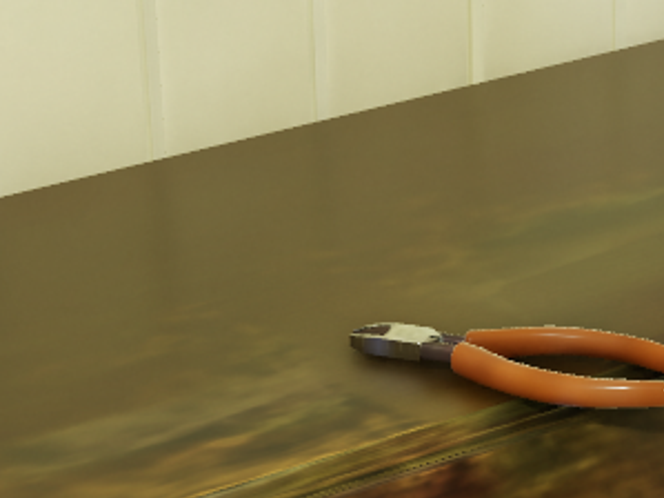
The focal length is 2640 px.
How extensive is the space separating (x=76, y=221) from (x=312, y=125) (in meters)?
0.137

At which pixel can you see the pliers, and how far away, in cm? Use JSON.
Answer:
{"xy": [494, 350], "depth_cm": 96.6}

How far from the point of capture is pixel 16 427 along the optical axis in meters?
0.938

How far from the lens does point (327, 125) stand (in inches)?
46.61

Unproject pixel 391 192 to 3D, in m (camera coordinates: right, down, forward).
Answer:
(0.025, -0.024, 1.115)

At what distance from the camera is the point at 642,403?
92.5 cm

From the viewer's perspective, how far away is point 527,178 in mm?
1123

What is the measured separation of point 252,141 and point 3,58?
11.8cm

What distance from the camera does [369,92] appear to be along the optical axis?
1.222m

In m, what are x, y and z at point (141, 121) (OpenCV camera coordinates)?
(-0.084, -0.056, 1.167)

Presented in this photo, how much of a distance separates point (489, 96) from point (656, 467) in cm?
30.9

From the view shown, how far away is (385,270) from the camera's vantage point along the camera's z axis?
1.046 m

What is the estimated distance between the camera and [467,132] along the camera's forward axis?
1172 mm

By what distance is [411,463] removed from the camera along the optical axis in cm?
91.6

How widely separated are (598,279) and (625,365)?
7.4 centimetres
